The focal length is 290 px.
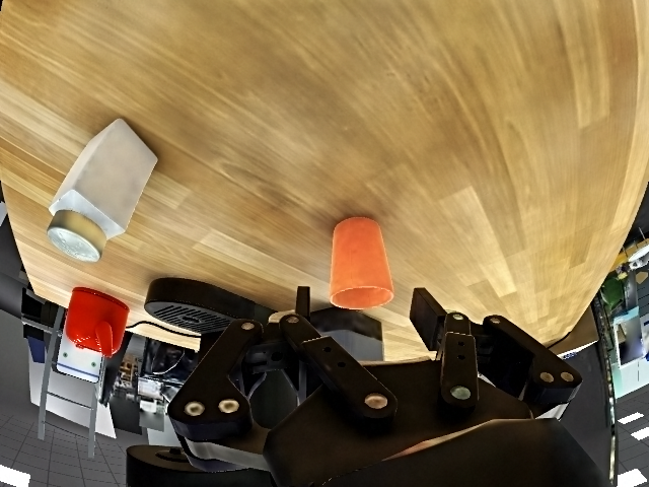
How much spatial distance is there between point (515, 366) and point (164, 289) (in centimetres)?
30.1

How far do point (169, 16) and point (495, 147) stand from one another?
0.169 metres

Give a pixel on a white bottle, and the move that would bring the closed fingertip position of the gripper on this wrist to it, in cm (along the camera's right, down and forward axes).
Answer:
[118,176], offset (-12.0, -6.6, -6.1)

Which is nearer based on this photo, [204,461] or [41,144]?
[204,461]

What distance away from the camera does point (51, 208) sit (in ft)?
0.302

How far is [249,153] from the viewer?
0.464 feet

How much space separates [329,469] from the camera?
0.051 meters

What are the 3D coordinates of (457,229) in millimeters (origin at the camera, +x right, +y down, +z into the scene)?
(102, -10, 202)

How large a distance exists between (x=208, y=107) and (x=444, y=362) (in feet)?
0.468

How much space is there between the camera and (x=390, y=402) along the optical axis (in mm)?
66

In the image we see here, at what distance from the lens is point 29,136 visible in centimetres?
10.4

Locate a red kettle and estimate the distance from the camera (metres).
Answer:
(98, 324), 0.309 metres

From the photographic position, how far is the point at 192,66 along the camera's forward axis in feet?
0.314

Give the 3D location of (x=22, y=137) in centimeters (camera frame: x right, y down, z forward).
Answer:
(-19.9, -7.0, 10.2)

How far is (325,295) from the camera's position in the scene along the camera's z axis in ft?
1.022

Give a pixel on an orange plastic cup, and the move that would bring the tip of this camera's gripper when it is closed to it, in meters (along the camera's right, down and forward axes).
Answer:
(371,288), offset (0.011, -0.003, 0.025)

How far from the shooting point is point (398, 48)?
0.093 metres

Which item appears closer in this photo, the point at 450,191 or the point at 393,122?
the point at 393,122

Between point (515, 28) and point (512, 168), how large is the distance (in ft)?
0.294

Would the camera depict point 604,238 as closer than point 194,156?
No
